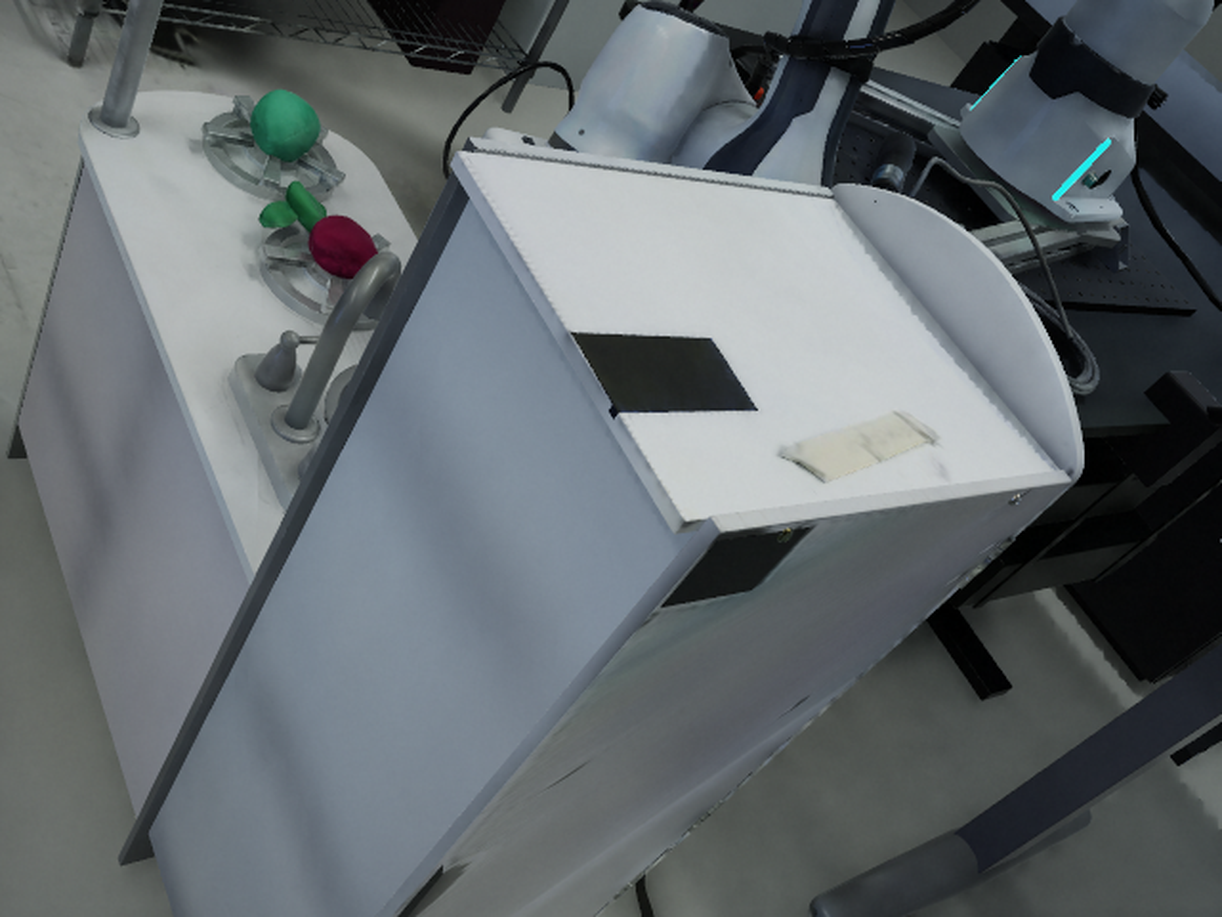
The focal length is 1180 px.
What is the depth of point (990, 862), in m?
1.56
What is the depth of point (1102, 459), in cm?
164.9
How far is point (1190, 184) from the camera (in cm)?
228.1
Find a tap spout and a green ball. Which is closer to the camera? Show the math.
Tap spout: at (363, 285), depth ≈ 85.3 cm
Green ball: at (291, 130), depth ≈ 112.1 cm
Compare the depths: 85.3 < 112.1
Closer: tap spout
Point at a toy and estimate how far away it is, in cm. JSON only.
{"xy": [331, 239], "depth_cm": 104.4}
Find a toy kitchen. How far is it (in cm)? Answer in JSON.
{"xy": [888, 220], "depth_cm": 75.8}
